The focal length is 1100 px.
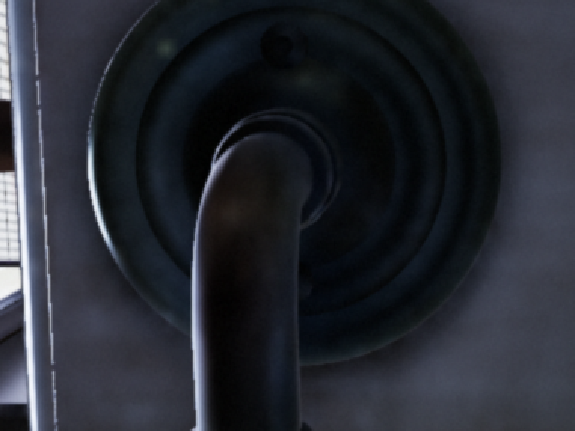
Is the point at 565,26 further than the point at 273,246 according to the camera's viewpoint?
Yes

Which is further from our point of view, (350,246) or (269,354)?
(350,246)

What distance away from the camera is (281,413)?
0.131 metres

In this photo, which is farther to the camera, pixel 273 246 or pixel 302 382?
pixel 302 382

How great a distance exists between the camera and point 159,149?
0.181 m

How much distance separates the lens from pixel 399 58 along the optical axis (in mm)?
174

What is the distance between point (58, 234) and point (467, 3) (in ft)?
0.263

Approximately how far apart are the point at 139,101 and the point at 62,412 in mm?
59

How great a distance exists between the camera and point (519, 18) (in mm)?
179

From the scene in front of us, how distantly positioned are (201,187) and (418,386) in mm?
51

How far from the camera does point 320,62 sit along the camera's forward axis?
6.93 inches

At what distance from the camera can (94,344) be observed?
195 millimetres

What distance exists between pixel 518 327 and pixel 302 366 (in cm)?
3.7

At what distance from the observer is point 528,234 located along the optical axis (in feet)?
0.600

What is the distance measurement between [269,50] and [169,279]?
4.2 cm

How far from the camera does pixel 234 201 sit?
13.4 cm

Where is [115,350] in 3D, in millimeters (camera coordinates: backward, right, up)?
(-195, -30, -24)

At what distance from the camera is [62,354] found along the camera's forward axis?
196 millimetres

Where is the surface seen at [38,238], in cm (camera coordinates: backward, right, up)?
(-19.7, -4.4, -0.4)

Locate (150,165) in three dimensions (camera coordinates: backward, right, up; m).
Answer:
(-0.181, -0.022, 0.008)
